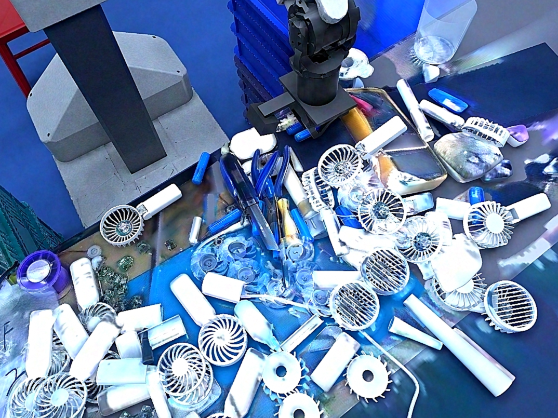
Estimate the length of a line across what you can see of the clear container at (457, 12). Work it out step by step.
Physical size ~ 7.6 cm
Edges: (420, 15), (463, 36)
Size in pixels = sqrt((463 - 420)**2 + (36 - 15)**2) = 48 px
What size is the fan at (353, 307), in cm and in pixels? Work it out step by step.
Physical size ~ 6.1 cm
Edges: (345, 281), (361, 329)
Size in pixels = sqrt((361 - 345)**2 + (329 - 281)**2) = 51 px
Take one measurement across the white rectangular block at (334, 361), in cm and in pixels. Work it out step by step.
Physical size ~ 7.1 cm
Edges: (318, 385), (352, 338)
Size in pixels = sqrt((352 - 318)**2 + (385 - 338)**2) = 58 px
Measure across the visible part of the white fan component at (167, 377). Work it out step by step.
Physical size ~ 13.3 cm
Edges: (108, 415), (202, 355)
Size in pixels = sqrt((202 - 108)**2 + (415 - 355)**2) = 112 px
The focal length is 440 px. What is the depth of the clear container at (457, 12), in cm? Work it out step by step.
Distance = focal length * physical size / size in pixels = 440 * 7.6 / 48 = 69.7 cm
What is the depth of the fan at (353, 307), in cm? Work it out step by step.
Distance = focal length * physical size / size in pixels = 440 * 6.1 / 51 = 52.6 cm
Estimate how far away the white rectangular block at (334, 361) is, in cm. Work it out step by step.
Distance = focal length * physical size / size in pixels = 440 * 7.1 / 58 = 53.9 cm
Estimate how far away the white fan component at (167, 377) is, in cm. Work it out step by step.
Distance = focal length * physical size / size in pixels = 440 * 13.3 / 112 = 52.2 cm
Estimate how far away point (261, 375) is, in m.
0.543
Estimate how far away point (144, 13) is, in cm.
203.2
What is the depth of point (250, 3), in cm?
106.9
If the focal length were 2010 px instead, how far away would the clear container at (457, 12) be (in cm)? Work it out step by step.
Distance = focal length * physical size / size in pixels = 2010 * 7.6 / 48 = 318.2 cm
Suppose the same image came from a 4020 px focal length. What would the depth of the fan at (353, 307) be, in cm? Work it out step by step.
Distance = focal length * physical size / size in pixels = 4020 * 6.1 / 51 = 480.8 cm
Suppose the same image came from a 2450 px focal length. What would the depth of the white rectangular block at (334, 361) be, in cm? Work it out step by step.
Distance = focal length * physical size / size in pixels = 2450 * 7.1 / 58 = 299.9 cm
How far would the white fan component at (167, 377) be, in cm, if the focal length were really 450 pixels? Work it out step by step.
Distance = focal length * physical size / size in pixels = 450 * 13.3 / 112 = 53.4 cm
